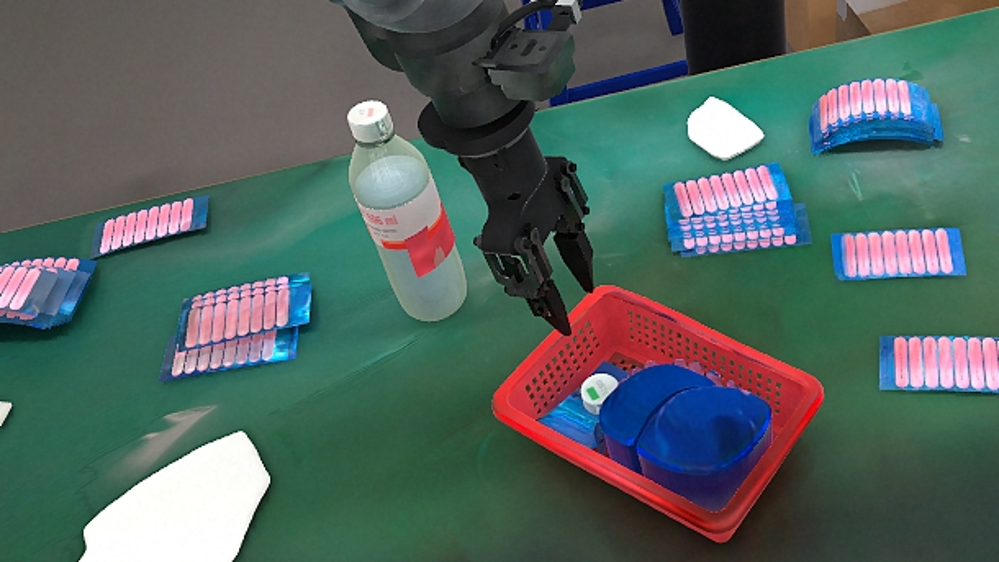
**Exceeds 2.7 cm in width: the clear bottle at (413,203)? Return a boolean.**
True

